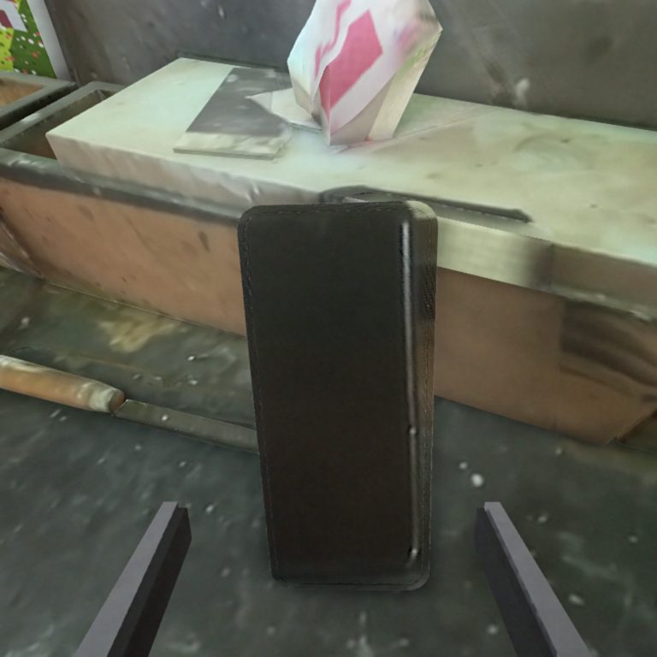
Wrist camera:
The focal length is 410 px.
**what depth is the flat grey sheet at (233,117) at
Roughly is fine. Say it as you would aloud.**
Eight inches

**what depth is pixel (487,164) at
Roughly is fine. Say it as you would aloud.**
Eight inches

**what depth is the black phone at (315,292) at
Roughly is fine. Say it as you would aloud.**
Seven inches

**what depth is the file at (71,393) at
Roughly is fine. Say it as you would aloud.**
Nine inches

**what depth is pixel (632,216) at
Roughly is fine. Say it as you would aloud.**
Seven inches

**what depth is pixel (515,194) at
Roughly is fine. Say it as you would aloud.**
Seven inches

